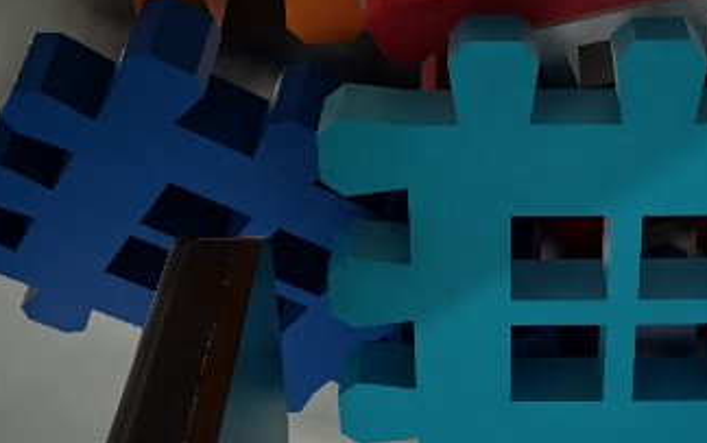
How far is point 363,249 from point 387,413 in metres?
0.016

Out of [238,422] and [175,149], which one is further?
[175,149]

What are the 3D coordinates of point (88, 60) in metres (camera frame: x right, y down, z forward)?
(-0.022, -0.013, 0.118)

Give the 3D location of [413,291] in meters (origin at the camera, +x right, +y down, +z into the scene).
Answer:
(0.005, 0.006, 0.113)

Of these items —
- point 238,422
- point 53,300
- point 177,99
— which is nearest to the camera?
point 238,422

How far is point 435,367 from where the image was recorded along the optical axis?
0.383 feet

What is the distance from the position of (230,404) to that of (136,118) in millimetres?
36

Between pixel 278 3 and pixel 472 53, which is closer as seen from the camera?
pixel 472 53

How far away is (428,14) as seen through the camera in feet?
0.348

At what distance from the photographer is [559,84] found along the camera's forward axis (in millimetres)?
111

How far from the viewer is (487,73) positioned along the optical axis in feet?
0.337

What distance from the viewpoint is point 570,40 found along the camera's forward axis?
0.107 m

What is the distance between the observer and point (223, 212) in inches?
5.21

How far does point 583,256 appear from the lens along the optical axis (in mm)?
132

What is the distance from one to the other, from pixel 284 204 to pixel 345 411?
0.019 meters

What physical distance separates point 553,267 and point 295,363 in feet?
0.124

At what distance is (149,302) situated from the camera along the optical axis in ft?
0.457
